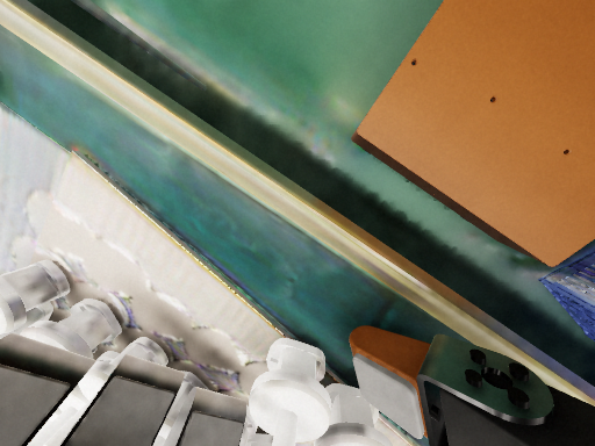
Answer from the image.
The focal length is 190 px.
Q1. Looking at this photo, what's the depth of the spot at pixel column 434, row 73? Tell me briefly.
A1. I'd estimate 390 mm.

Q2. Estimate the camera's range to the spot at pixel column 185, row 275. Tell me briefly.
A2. It's roughly 102 mm from the lens.

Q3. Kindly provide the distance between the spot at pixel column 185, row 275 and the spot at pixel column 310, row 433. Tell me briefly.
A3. approx 92 mm

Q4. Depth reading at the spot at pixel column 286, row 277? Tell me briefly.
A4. 96 mm from the camera.

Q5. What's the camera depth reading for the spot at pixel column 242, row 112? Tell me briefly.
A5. Somewhere near 764 mm.

